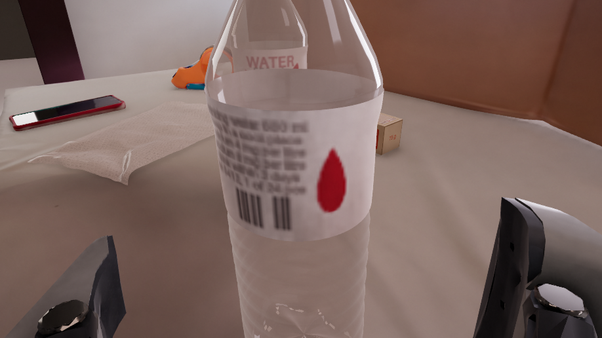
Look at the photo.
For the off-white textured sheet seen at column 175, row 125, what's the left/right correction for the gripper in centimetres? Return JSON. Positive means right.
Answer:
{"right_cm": -19.6}
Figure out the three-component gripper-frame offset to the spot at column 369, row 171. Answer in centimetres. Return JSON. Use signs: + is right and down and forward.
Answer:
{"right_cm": 2.7, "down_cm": -2.2, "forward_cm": 0.6}
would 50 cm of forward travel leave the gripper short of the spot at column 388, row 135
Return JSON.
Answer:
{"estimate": false}
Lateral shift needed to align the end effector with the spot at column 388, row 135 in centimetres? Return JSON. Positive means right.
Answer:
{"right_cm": 12.2}
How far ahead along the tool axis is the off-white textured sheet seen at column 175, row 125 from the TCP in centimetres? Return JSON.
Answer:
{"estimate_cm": 39.3}
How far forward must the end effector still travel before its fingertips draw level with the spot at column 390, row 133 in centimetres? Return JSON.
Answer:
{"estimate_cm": 29.9}
